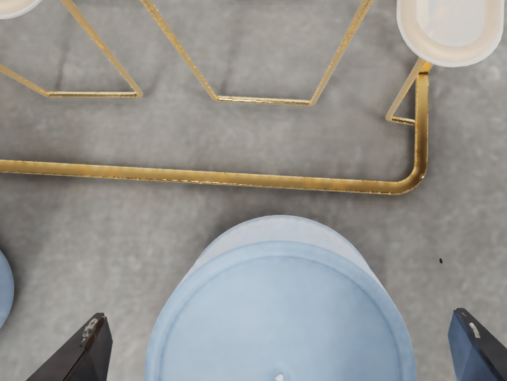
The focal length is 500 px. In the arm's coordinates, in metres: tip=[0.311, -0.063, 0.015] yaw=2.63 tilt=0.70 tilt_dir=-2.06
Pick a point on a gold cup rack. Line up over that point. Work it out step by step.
Gold cup rack: pixel (425, 12)
Where the gripper would land: (280, 298)
Error right in the image ~ 0.026 m
Error up in the image ~ 0.062 m
Image right, in the arm's axes = (cos(yaw), sin(yaw)) = (cos(2.63), sin(2.63)) = (-0.872, 0.490)
Image up, in the arm's axes = (-sin(yaw), cos(yaw)) = (-0.490, -0.872)
Move = error right * image right + error up * image up = 0.026 * (-0.872, 0.490) + 0.062 * (-0.490, -0.872) = (-0.053, -0.041) m
New position = tip + move = (0.311, -0.063) + (-0.053, -0.041) = (0.258, -0.104) m
Length of the move = sqrt((-0.053)**2 + (-0.041)**2) = 0.067 m
Lined up before the move (within 0.02 m)? 0.067 >= 0.02, so no
